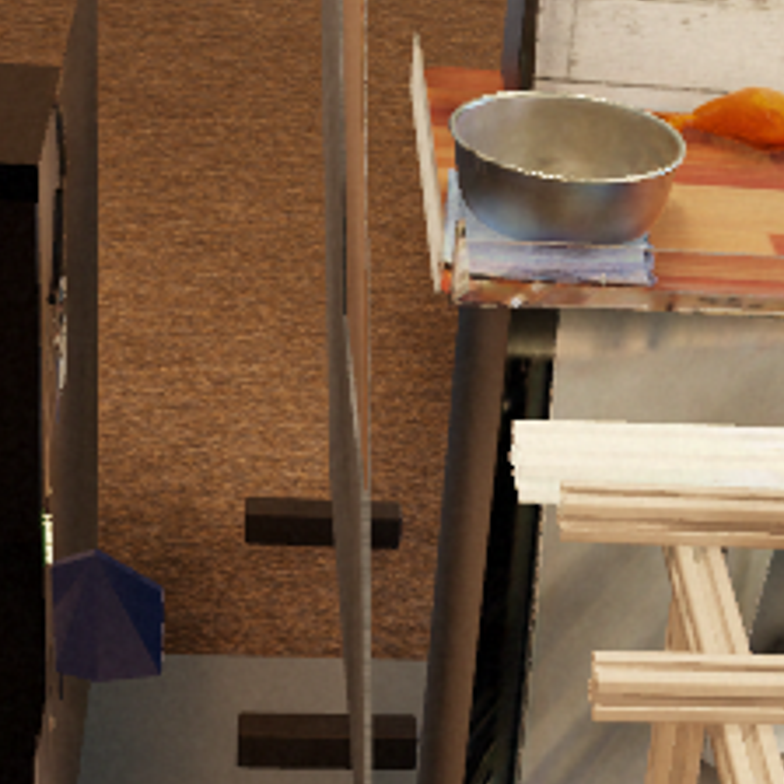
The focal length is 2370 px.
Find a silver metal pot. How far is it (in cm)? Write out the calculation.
Pixel: (551, 194)
Endpoints: (455, 168), (678, 168)
Size in pixels = 678 − 455 = 223 px
Real size ≈ 10.8 cm
Depth = focal length × real size ÷ size in pixels = 2370 × 10.8 ÷ 223 = 114.8 cm
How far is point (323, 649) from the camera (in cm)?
177.6
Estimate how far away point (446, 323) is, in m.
2.275
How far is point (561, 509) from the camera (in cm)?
99.0
